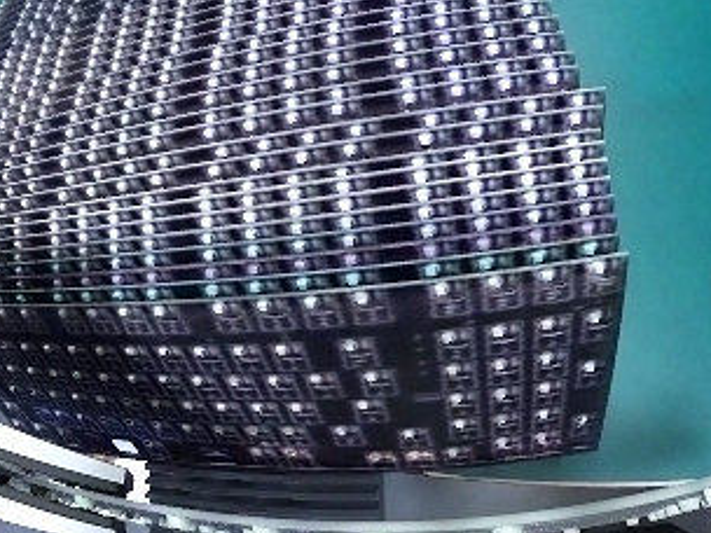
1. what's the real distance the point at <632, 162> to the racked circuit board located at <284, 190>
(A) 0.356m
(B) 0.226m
B
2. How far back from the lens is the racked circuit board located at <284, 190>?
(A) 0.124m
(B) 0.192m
B
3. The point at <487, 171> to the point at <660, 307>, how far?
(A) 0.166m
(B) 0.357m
A
